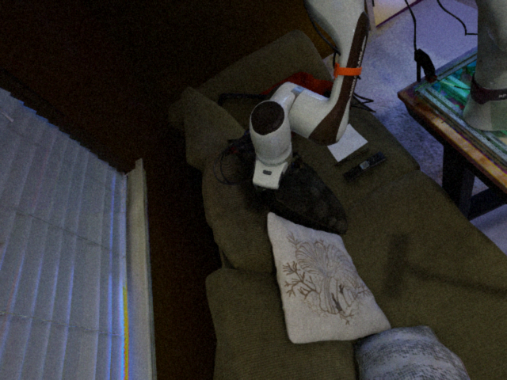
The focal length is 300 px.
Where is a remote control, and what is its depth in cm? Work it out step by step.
Location: (354, 174)
Endpoints: (345, 178), (383, 155)
Apparent size = √((383 − 345)² + (178 − 155)²) = 44 px
True size ≈ 19.4 cm
Distance from the camera = focal length × true size ÷ apparent size = 300 × 19.4 ÷ 44 = 132.3 cm
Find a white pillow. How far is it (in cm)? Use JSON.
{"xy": [306, 279], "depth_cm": 91.7}
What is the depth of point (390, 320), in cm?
103.2
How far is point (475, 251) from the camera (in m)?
0.999
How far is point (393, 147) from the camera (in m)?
1.341
